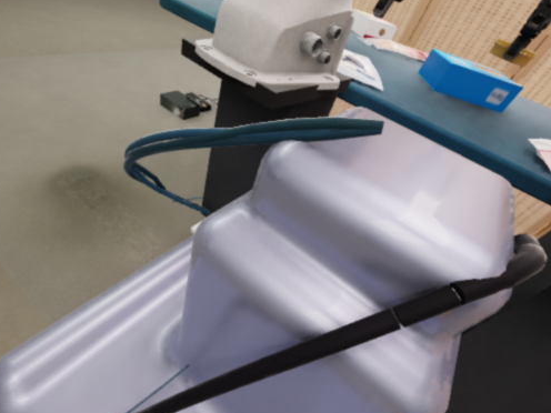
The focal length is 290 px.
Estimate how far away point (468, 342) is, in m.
0.38
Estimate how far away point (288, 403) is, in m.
0.29
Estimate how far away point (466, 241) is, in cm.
19.0
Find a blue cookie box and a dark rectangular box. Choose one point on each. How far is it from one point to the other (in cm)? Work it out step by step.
Blue cookie box: at (501, 94), depth ≈ 61.0 cm
Dark rectangular box: at (176, 98), depth ≈ 179.1 cm
Gap across the image ≈ 114.5 cm
Depth gap = 179.1 − 61.0 = 118.1 cm
Total distance = √(gap across the image² + depth gap²) = √(114.5² + 118.1²) = 164.5 cm
